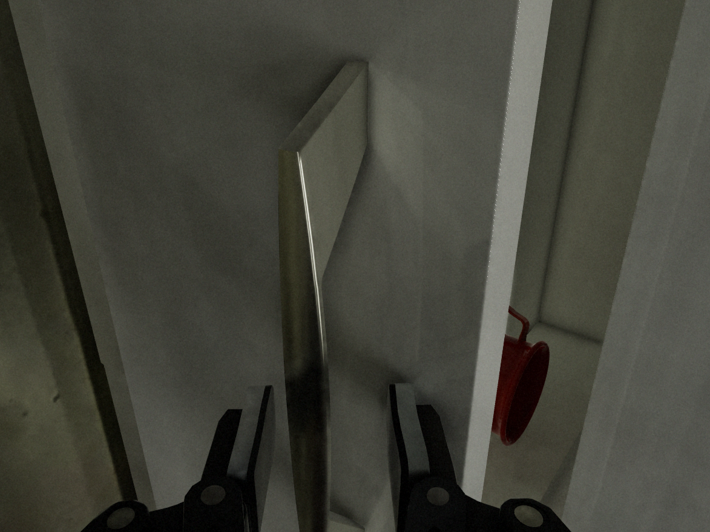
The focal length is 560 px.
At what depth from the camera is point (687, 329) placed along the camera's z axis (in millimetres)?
269

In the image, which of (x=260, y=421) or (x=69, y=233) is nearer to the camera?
(x=260, y=421)

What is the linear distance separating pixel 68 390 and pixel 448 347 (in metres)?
0.831

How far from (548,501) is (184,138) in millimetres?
483

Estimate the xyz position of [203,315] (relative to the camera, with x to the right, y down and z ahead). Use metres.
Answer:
(-0.060, 0.020, 0.224)

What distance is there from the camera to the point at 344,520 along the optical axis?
19.3cm

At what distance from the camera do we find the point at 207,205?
19.6 centimetres

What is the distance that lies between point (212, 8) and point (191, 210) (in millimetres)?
71

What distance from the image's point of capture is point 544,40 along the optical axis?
0.408ft

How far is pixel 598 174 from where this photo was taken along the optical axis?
63.0 cm

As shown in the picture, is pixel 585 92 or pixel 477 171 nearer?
pixel 477 171

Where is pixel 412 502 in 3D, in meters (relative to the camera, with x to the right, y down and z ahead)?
(0.012, 0.051, 0.122)

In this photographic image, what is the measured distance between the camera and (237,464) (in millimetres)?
132

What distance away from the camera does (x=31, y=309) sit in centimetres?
75.1

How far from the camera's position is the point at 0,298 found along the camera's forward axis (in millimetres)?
715

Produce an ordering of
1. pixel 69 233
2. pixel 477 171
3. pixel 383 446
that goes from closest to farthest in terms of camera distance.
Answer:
pixel 477 171 → pixel 383 446 → pixel 69 233

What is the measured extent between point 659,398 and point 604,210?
1.295 ft

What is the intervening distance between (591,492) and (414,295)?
254mm

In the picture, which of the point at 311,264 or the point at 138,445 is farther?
the point at 138,445

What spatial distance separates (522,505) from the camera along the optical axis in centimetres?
12.1

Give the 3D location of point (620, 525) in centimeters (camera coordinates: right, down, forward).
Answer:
(15.5, 15.1, 33.2)

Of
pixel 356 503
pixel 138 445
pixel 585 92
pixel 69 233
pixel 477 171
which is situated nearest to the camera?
pixel 477 171

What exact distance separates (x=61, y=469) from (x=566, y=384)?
0.745 metres
